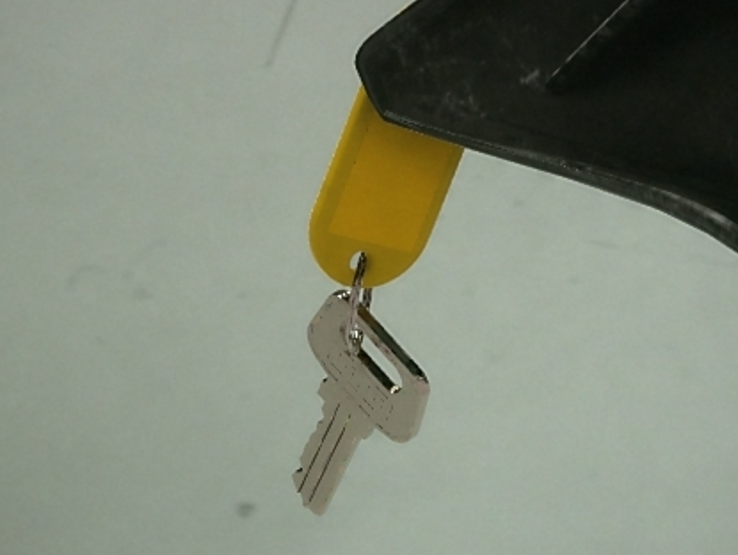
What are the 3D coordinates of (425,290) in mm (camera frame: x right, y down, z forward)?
(12, 3, 912)

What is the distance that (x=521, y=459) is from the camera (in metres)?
0.875

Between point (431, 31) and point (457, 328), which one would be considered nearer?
point (431, 31)

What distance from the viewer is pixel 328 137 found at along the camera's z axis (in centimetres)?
94.8

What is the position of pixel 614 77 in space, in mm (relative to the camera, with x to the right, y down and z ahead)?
(36, -29, 608)

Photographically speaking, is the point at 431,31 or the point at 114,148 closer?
the point at 431,31

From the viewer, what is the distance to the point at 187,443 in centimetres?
87.3

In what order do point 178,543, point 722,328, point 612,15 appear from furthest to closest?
point 722,328
point 178,543
point 612,15

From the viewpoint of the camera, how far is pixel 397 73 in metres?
0.634

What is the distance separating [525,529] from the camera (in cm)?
86.0

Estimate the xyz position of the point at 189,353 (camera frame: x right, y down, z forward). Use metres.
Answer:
(-0.038, 0.016, 0.893)

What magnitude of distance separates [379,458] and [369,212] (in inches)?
8.98

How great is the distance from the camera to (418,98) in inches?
24.86

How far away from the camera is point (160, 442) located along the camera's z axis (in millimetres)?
873

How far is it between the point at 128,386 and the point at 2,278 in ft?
0.141

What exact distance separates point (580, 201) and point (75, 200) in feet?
0.368

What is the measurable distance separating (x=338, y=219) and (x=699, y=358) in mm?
266

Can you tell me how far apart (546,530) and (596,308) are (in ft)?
0.227

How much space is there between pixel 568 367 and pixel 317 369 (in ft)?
0.176

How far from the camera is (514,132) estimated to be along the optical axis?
0.620m

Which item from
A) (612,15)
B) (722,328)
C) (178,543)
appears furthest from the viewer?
(722,328)

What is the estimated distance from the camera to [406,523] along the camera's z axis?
859 mm
